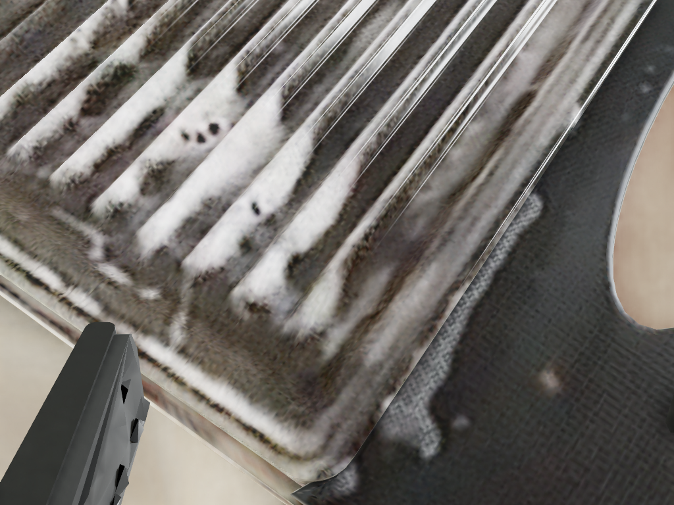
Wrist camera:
the spot at pixel (25, 49) approach depth from the fingertips (millimeters): 86
the spot at pixel (479, 411) from gripper fingertips (millimeters): 27
the spot at pixel (145, 338) from gripper fingertips (millimeters): 50
the spot at pixel (25, 49) left or right of hand: left
